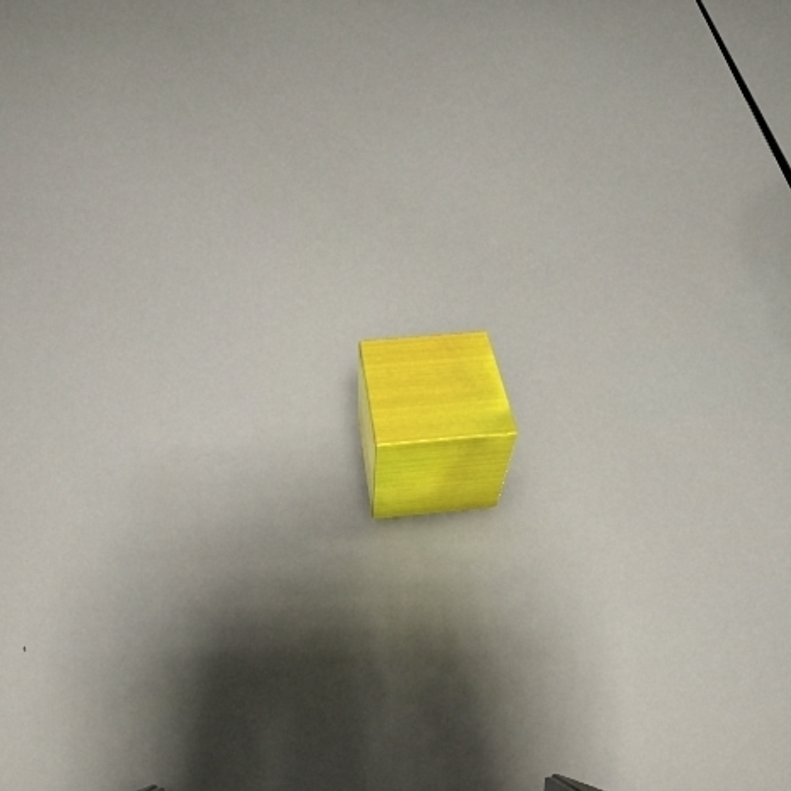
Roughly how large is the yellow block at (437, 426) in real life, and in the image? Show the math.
True size ≈ 6.9 cm
Endpoints: (429, 336), (446, 512)
Apparent size = √((446 - 429)² + (512 - 336)²) = 177 px
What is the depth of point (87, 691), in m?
0.254
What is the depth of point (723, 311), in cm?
37.2
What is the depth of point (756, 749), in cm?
24.5
